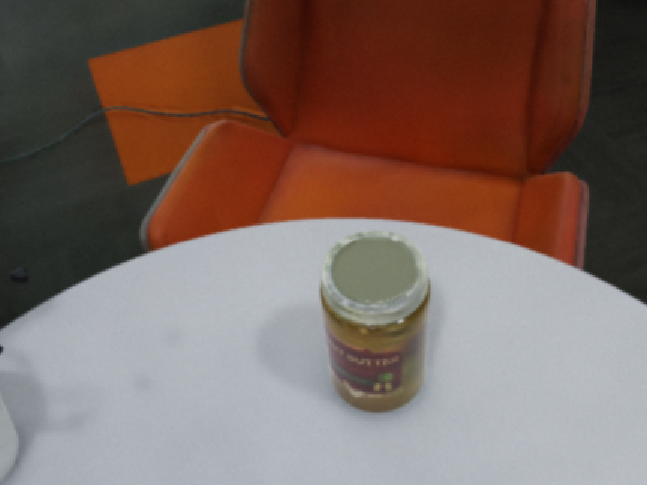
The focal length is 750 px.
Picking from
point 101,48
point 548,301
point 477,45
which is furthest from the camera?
point 101,48

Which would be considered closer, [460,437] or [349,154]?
[460,437]

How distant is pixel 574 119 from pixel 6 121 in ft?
5.489

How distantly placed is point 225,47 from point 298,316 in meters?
1.768

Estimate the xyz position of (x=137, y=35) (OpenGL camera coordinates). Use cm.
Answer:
(-59.8, 66.6, -243.0)

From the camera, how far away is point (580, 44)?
42.28 inches

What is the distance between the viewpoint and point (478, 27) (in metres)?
1.174

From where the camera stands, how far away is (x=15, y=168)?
6.717ft

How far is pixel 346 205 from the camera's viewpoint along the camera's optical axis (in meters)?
1.232

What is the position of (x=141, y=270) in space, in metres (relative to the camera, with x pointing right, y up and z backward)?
(-0.193, -0.029, -0.804)

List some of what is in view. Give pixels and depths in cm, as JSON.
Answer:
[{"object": "peanut butter jar", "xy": [397, 357], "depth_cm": 60.1}]

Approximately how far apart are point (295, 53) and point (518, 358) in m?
0.760

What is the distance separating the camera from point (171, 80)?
2.261 m

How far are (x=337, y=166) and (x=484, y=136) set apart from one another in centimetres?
25.4

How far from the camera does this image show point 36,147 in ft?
6.885

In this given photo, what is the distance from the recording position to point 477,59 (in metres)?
1.200

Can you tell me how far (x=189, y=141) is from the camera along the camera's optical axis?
2073 millimetres

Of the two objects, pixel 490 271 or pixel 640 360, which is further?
pixel 490 271
